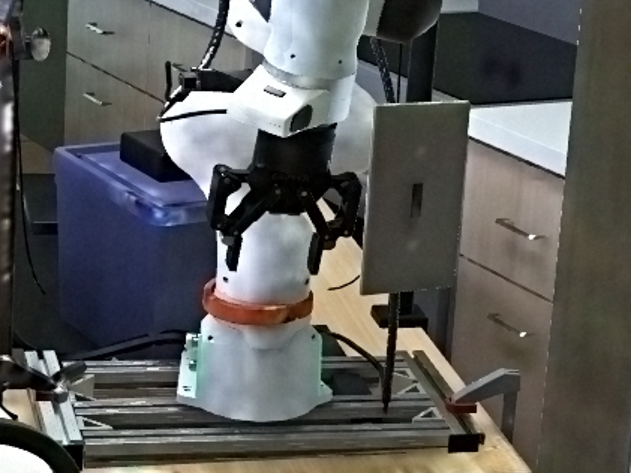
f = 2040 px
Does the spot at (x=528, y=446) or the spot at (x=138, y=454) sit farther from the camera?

the spot at (x=528, y=446)

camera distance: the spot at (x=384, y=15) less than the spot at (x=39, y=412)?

yes

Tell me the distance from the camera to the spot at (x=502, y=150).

3.26 m

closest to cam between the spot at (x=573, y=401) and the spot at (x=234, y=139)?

the spot at (x=573, y=401)

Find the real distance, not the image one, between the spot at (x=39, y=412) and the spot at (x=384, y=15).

0.75 m

